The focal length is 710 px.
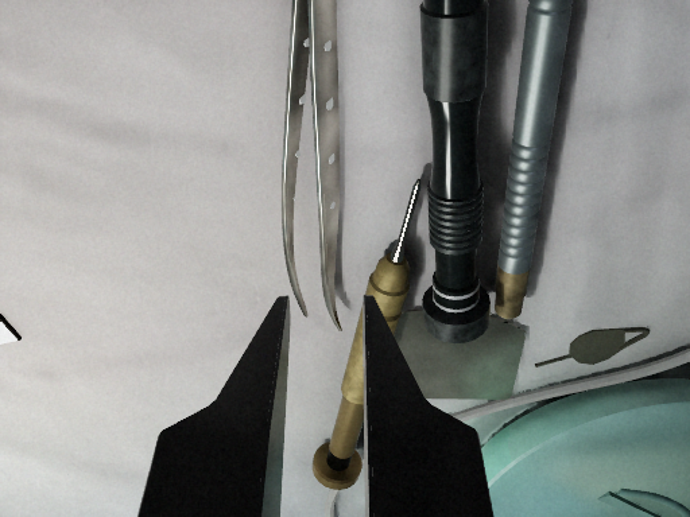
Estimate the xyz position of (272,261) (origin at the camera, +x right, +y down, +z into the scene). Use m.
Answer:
(-0.019, 0.001, 0.182)

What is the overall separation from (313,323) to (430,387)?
0.144 ft

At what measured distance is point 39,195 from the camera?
0.168 m

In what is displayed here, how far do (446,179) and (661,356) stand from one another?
0.102m

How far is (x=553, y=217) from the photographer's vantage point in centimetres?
17.3

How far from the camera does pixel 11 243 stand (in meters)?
0.178

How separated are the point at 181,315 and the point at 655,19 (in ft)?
0.447

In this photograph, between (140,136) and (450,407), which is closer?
(140,136)

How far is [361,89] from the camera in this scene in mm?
149

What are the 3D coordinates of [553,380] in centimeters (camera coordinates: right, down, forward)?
(6.3, 3.7, 21.6)

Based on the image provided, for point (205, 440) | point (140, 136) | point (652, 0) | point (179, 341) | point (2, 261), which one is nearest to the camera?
point (205, 440)

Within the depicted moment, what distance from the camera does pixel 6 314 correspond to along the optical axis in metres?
0.196

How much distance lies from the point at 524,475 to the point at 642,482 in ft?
0.129

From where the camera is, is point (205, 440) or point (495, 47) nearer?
point (205, 440)

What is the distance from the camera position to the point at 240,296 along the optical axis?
19.1 cm

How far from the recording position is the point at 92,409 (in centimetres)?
22.6

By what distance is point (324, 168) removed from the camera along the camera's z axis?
154mm
